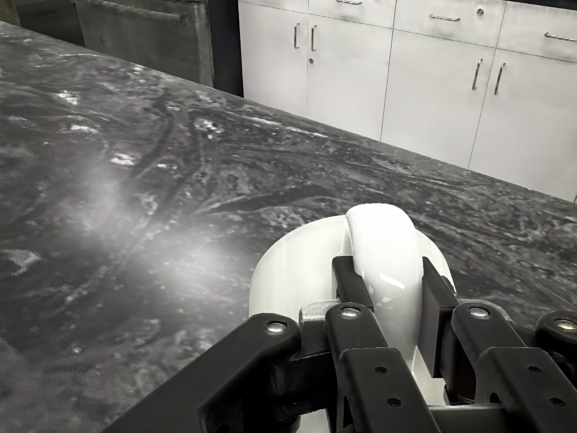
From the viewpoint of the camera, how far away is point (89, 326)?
0.32 metres

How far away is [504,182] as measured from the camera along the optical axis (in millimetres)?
456

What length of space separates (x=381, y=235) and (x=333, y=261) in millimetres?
19

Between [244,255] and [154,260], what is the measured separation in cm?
6.4

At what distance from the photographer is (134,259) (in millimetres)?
369

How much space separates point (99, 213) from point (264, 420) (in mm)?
334

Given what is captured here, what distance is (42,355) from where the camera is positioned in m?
0.30

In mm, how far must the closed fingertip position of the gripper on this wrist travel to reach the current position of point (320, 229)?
60

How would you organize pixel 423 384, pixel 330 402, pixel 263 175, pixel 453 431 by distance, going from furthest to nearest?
pixel 263 175 → pixel 423 384 → pixel 330 402 → pixel 453 431

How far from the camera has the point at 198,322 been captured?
0.32 m

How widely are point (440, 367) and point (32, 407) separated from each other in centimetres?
22.9

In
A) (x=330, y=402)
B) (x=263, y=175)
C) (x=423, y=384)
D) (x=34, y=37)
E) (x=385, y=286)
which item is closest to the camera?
(x=330, y=402)

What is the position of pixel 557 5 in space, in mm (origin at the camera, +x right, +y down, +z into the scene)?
(840, -657, 1606)

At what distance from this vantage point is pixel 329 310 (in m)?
0.12

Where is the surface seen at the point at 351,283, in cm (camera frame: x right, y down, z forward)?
(1.8, 1.9, 14.4)

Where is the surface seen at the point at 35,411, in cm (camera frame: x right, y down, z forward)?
(-13.2, 10.2, 26.9)

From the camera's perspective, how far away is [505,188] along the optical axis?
1.470 ft

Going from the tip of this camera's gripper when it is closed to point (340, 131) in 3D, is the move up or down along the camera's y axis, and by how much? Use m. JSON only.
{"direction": "up", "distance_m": 0.111}

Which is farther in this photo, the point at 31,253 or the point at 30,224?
the point at 30,224

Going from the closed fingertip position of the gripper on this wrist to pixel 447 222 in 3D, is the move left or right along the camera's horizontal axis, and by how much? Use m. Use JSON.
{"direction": "right", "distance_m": 0.096}

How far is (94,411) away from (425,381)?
183mm

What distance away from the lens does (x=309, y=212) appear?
418 millimetres

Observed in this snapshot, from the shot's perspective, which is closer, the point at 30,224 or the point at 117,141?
the point at 30,224

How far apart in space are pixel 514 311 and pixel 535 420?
0.884 ft

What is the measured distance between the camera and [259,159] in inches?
19.28

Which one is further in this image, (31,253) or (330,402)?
(31,253)

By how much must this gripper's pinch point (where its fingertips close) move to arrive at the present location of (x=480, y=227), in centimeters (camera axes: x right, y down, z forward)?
(12.0, -1.3, 23.2)
